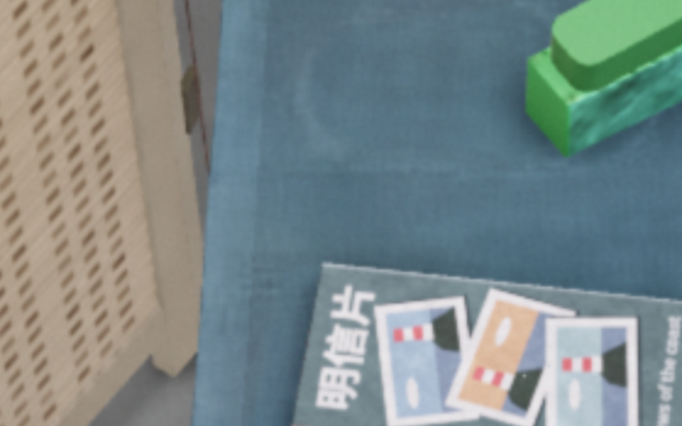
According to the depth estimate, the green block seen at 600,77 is 1.50 metres from the camera.
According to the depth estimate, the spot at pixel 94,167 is 2.11 metres from the camera.
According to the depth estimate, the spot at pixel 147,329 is 2.28 metres from the camera.
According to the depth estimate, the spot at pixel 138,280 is 2.24 metres from the camera.
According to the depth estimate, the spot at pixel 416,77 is 1.55 metres from the camera.
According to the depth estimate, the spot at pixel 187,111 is 2.16 metres from the camera.
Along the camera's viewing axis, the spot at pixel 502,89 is 1.55 metres out.
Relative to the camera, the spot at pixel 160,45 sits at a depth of 2.10 metres.
